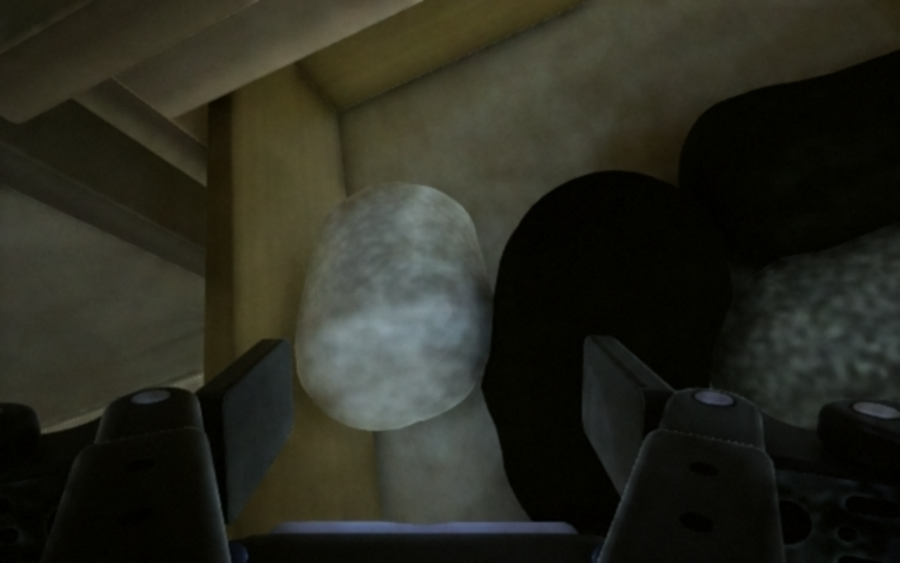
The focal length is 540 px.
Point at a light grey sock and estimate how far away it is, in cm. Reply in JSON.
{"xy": [381, 342], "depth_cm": 16.8}
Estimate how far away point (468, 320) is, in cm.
17.5
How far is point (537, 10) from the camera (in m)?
0.268
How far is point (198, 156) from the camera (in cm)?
21.8
